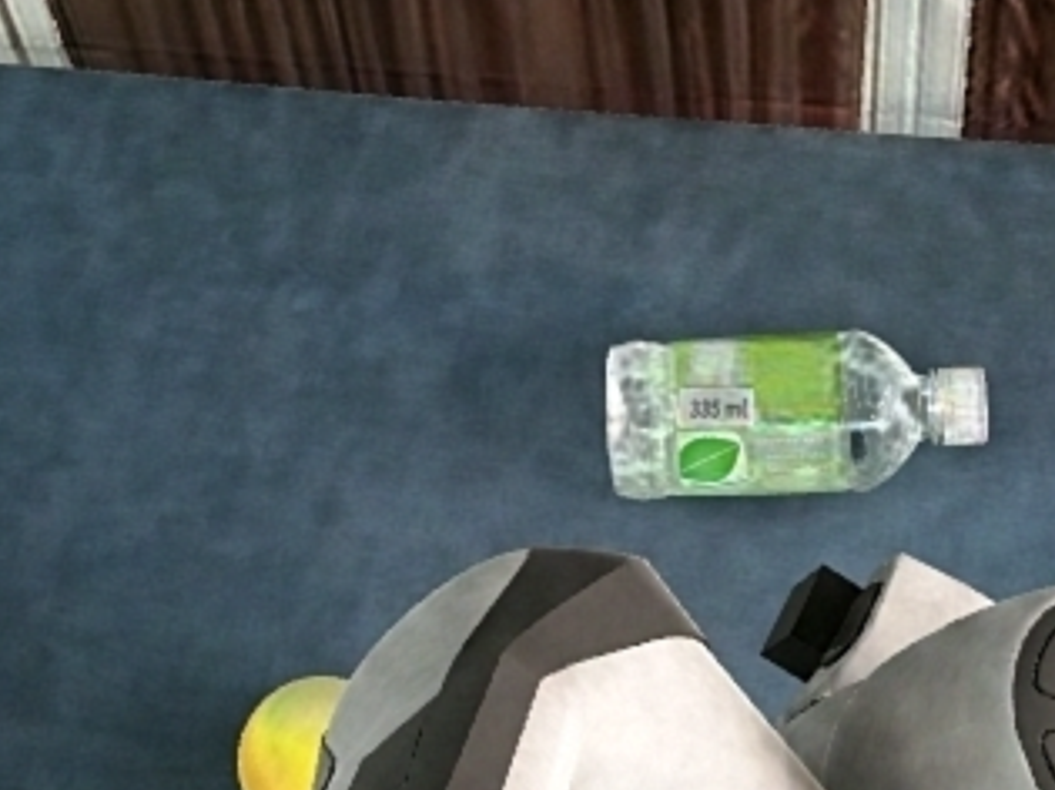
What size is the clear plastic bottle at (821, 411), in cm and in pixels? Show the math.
Actual size ~ 14.3 cm
Endpoints: (607, 421), (944, 406)
Size in the image = sqrt((944 - 607)**2 + (421 - 406)**2) = 337 px
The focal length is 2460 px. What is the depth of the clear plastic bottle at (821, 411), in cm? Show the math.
Depth = focal length * actual size / size in the image = 2460 * 14.3 / 337 = 104.4 cm
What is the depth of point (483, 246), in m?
1.151
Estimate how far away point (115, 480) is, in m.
1.085
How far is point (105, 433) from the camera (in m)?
1.100
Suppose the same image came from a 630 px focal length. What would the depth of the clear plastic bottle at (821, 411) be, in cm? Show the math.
Depth = focal length * actual size / size in the image = 630 * 14.3 / 337 = 26.7 cm
